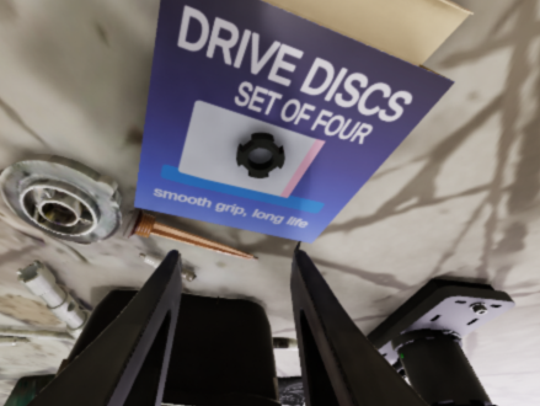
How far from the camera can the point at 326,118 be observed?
0.124 m

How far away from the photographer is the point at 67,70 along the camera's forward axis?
11.9cm

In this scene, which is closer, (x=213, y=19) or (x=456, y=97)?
(x=213, y=19)

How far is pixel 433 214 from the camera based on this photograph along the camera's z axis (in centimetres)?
22.3

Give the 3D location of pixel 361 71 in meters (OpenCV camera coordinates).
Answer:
(0.037, -0.058, 0.109)

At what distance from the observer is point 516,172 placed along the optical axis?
0.197 metres

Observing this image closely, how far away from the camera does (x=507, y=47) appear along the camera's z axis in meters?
0.136

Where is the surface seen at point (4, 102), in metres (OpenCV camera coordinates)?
(-0.163, -0.061, 0.127)

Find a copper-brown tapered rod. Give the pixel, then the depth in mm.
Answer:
(134, 225), 176 mm

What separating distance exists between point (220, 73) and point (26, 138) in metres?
0.148

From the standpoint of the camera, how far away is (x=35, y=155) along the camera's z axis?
0.150 m

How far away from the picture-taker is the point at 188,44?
94 millimetres

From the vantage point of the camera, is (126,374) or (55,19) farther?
(55,19)

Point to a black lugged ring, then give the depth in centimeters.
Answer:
(242, 155), 12.7 centimeters

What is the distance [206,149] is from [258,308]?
0.739ft

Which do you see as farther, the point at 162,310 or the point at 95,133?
the point at 95,133

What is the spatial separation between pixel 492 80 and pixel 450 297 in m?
0.197

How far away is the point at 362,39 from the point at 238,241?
176mm

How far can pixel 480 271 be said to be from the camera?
11.24 inches
